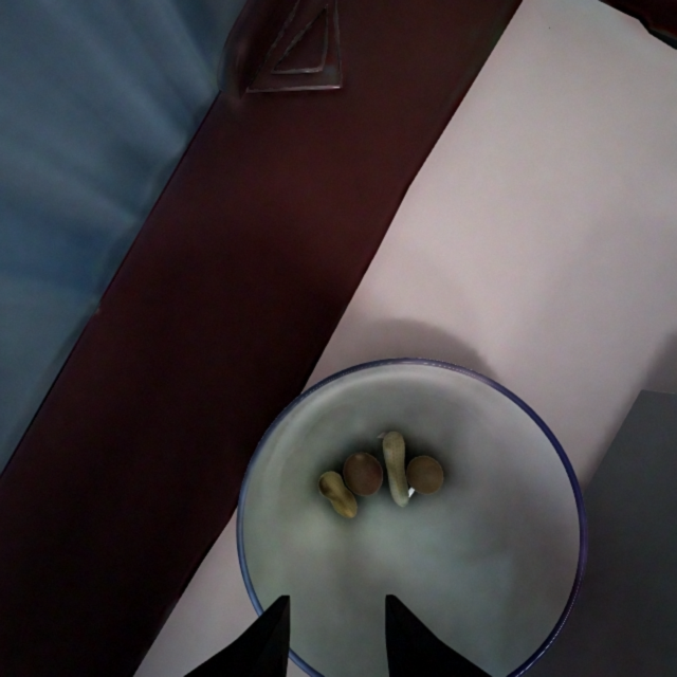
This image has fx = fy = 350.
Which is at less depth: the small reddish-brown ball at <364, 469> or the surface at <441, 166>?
small reddish-brown ball at <364, 469>
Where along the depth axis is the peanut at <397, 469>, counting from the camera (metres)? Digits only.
0.193
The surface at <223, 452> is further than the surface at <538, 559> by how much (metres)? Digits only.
0.066
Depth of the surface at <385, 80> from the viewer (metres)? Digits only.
0.221
